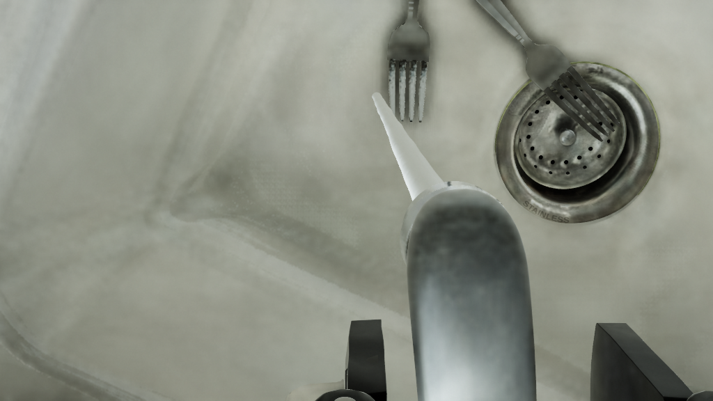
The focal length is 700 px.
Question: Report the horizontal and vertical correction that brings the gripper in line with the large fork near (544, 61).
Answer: Approximately 9.7 cm to the right and 6.5 cm up.

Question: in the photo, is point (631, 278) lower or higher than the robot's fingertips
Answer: In the photo, point (631, 278) appears higher than the robot's fingertips.

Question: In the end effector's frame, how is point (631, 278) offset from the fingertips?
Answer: The fingertips will meet point (631, 278) after a gripper-frame move of 16.8 cm to the right, 8.8 cm down and 32.4 cm forward.

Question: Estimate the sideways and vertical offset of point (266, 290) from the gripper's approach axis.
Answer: The in-plane displacement from the gripper axis to point (266, 290) amounts to 9.0 cm to the left and 8.3 cm down.

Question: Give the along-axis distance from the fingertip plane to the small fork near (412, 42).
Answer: It's 32.0 cm.

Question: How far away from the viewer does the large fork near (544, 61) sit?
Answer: Roughly 47.2 cm from the viewpoint.

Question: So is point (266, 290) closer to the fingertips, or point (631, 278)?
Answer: I'd say point (266, 290).

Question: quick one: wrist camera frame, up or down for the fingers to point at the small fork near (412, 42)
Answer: I'd say up.

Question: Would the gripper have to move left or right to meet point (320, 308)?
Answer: I'd say left.

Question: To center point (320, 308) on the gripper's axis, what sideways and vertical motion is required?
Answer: The sideways and vertical offset from the gripper's axis to point (320, 308) is 5.5 cm to the left and 9.9 cm down.

